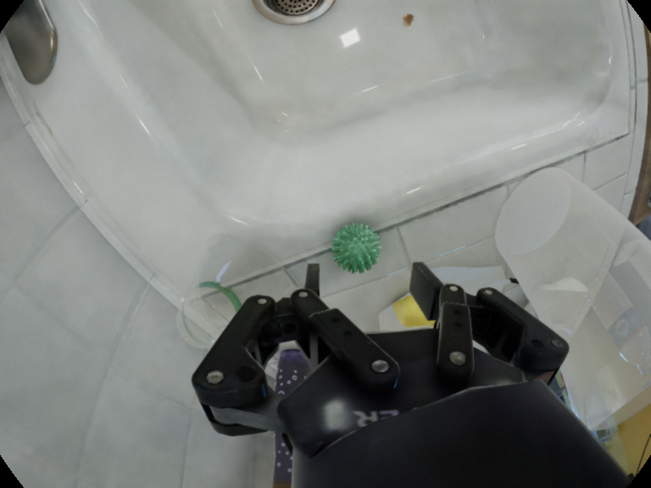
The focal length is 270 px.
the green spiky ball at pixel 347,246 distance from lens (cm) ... 20.2
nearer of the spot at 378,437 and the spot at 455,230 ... spot at 378,437
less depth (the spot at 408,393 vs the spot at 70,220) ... spot at 408,393
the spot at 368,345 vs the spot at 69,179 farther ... spot at 69,179
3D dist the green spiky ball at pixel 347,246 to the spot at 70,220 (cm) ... 25.8
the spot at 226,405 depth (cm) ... 6.7
